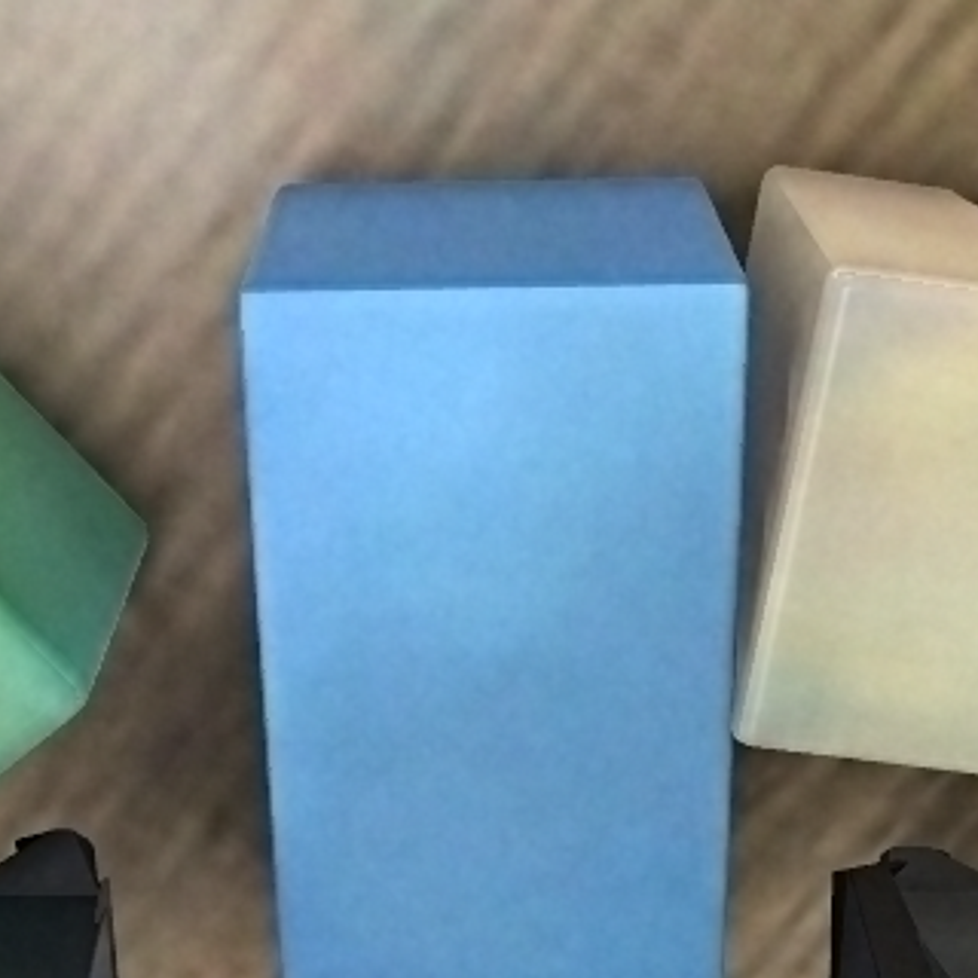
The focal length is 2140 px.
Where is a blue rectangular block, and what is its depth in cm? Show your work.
Position in the image: (423, 600)
Endpoints: (256, 618), (735, 618)
Size in pixels = 735 - 256 = 479 px
Physical size ≈ 2.8 cm
Distance = focal length × physical size / size in pixels = 2140 × 2.8 / 479 = 12.5 cm
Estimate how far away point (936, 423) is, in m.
0.12
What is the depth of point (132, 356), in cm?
14.9
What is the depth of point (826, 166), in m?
0.14
